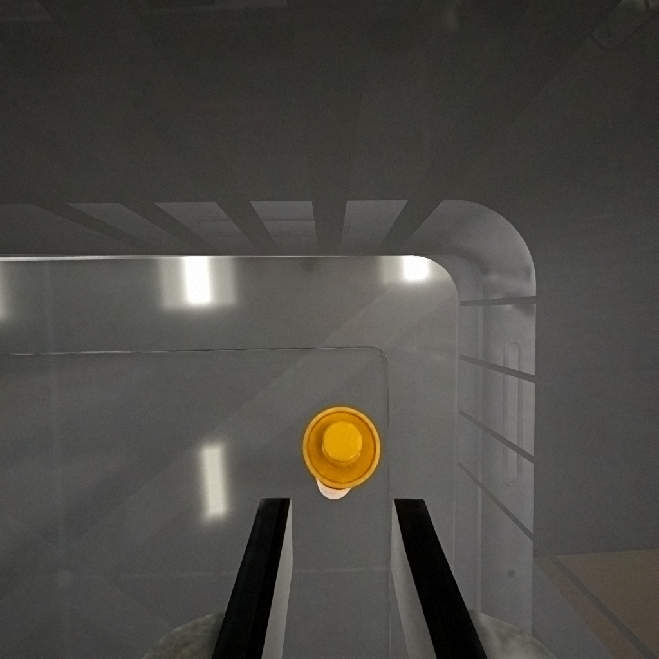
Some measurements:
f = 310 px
Input: What depth does the camera see point (502, 626) at? A rough figure will do.
Output: 2 inches.
Input: What depth does the camera see point (457, 621) at? A rough figure will do.
Output: 2 inches.
Input: What depth does the camera see point (519, 634) at? A rough figure will do.
Output: 2 inches.
Input: What depth does the camera see point (316, 445) at? A rough figure will do.
Output: 3 inches.
